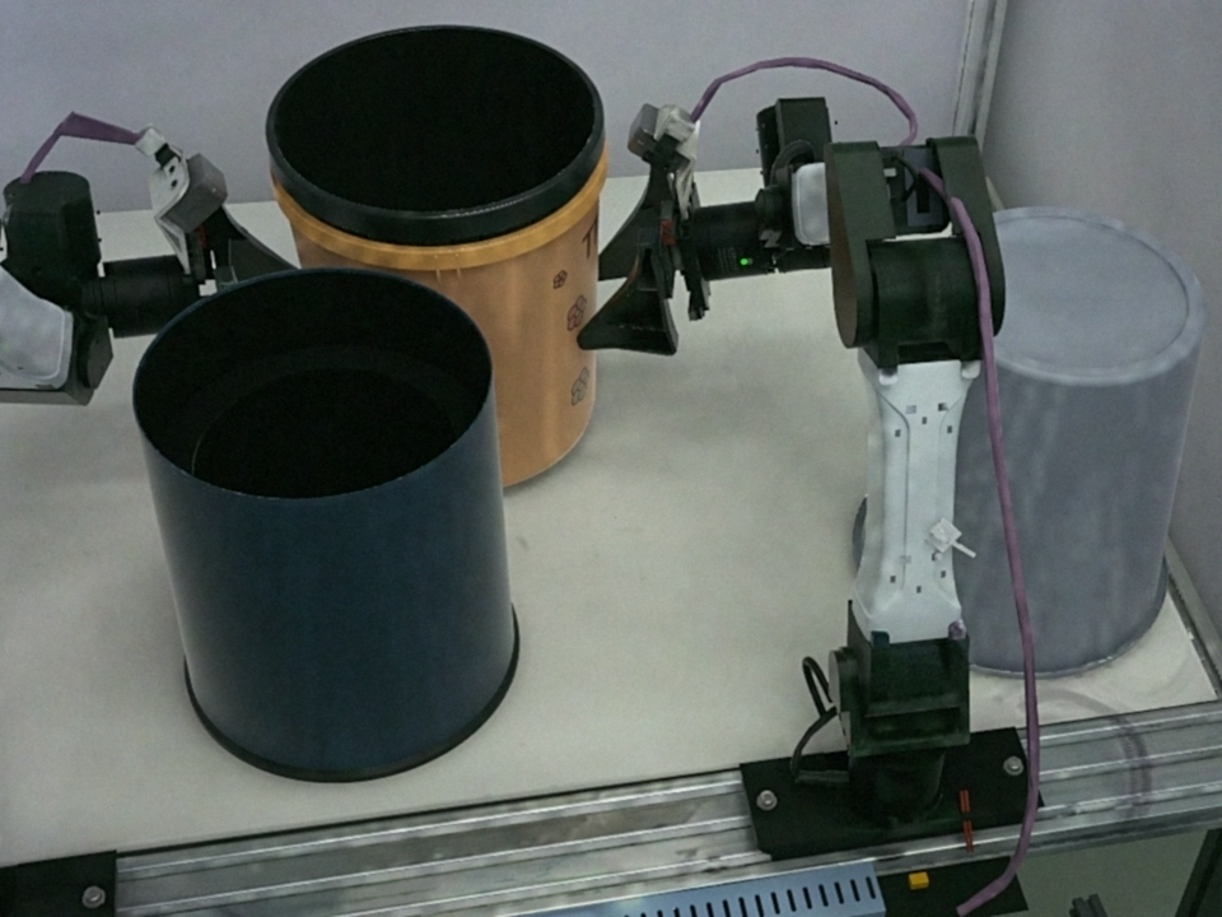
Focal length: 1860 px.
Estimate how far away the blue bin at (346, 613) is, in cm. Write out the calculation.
Actual span ~ 35.2 cm
Edge pixels: (290, 270), (386, 777)
Span in the image = sqrt((386 - 290)**2 + (777 - 270)**2) = 516 px
Distance = focal length * actual span / span in the image = 1860 * 35.2 / 516 = 126.9 cm
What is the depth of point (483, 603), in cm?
125.6
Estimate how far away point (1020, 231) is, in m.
1.33
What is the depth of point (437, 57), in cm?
142.8
